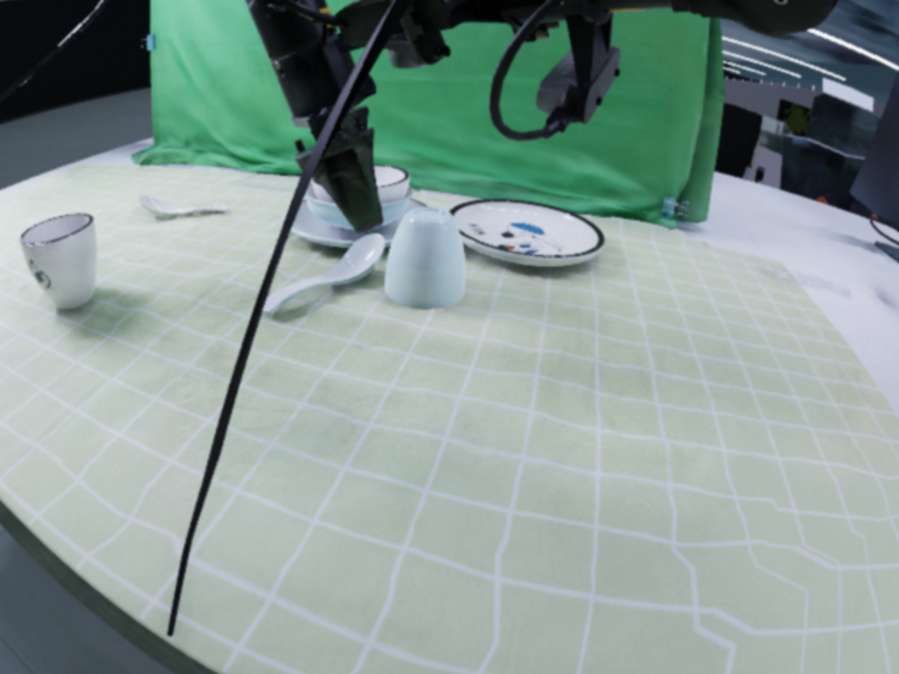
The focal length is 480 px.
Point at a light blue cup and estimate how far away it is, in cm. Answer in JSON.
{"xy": [424, 271], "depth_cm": 39.7}
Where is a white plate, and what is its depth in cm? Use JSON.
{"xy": [507, 223], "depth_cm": 59.3}
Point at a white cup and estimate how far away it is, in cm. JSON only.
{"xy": [68, 277], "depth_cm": 35.4}
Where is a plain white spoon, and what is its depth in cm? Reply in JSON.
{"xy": [349, 270], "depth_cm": 46.1}
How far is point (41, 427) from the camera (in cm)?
24.9
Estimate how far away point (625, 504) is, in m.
0.233
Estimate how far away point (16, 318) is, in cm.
35.5
